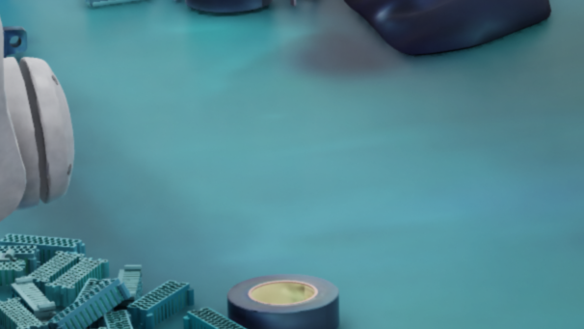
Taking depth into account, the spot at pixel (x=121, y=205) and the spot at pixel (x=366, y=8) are 0.4 m apart.
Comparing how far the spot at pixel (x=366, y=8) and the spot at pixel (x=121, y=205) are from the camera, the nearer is the spot at pixel (x=121, y=205).
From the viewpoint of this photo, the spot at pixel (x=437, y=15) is 2.8 m away.
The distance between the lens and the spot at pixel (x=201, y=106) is 2.7 m.
